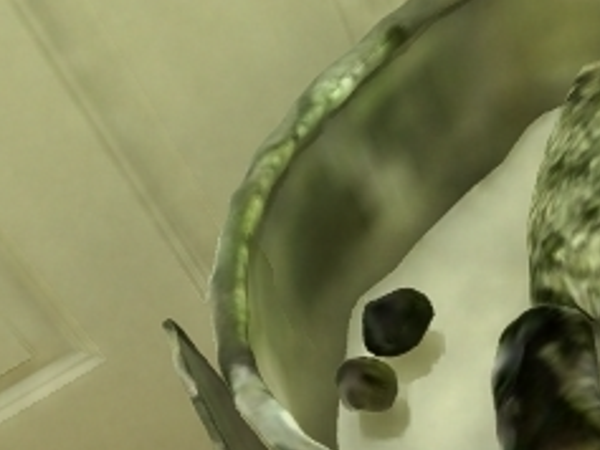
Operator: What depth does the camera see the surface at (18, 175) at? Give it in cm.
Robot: 100.9cm
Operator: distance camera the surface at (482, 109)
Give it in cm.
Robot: 101.5cm
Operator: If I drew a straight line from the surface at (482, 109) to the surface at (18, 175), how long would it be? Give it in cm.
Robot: 34.2cm
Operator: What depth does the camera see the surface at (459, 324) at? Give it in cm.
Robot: 92.3cm
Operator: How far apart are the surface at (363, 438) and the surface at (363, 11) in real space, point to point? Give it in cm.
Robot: 33.5cm
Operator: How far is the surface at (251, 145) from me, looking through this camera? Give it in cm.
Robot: 108.0cm
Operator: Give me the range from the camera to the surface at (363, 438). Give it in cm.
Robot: 91.1cm
